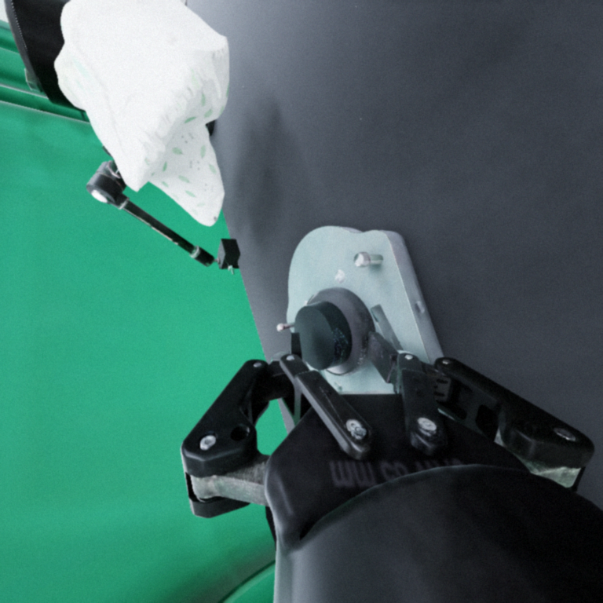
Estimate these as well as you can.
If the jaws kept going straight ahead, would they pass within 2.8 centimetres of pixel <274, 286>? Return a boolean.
False

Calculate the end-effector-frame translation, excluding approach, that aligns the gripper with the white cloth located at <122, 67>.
Left: 17.5 centimetres, then up: 22.3 centimetres.

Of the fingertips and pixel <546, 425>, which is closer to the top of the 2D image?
The fingertips.

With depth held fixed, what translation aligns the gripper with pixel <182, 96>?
Left: 13.4 centimetres, then up: 21.1 centimetres.

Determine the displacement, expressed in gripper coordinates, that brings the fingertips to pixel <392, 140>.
Right: 4.8 centimetres, then up: 15.9 centimetres, then forward: 3.4 centimetres.

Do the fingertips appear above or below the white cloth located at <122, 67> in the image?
Below.

